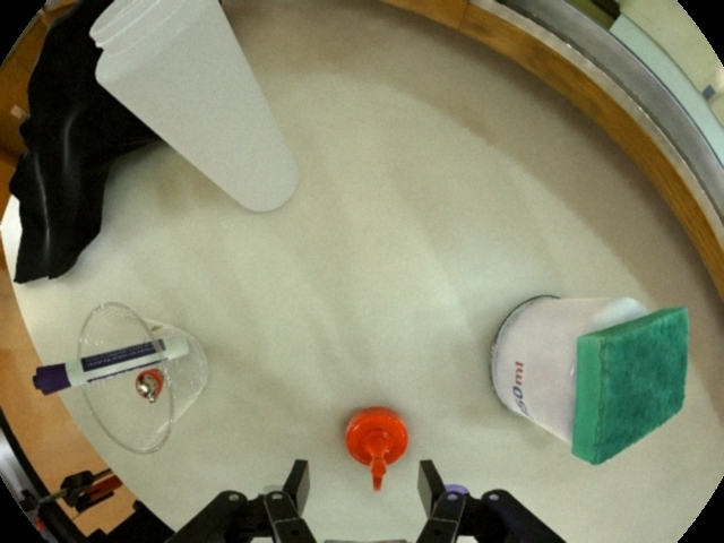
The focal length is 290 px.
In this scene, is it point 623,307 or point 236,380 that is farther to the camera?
point 236,380

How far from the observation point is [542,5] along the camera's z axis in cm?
9.0

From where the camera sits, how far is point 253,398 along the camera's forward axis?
186 mm

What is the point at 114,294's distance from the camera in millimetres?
198

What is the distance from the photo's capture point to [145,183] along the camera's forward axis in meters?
0.210

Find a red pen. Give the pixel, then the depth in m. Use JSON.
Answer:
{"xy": [153, 379], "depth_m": 0.092}

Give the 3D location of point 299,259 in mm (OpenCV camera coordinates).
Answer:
(-44, -8, 197)

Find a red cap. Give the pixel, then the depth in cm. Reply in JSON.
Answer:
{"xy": [373, 445], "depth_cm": 15.4}

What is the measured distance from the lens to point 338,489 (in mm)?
176

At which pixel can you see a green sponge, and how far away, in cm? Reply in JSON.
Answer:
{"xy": [651, 380], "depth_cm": 7.7}

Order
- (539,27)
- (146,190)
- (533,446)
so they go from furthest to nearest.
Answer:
(146,190) → (533,446) → (539,27)

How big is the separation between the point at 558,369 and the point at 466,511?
0.259 feet

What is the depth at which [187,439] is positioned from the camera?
0.182 m

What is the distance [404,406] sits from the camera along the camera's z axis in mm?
183

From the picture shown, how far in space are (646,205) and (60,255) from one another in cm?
63.4

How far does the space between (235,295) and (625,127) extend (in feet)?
0.958

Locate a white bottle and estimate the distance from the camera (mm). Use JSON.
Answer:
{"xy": [214, 122], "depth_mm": 95}

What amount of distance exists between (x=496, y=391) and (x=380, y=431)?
0.088m

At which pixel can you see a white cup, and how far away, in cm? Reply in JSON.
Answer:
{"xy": [556, 325], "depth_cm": 13.0}

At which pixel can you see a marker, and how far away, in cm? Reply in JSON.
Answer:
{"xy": [97, 364], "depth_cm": 11.9}

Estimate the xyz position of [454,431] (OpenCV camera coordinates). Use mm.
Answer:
(67, 117, 180)

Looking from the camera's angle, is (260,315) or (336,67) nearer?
(260,315)

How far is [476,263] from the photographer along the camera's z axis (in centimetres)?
19.4
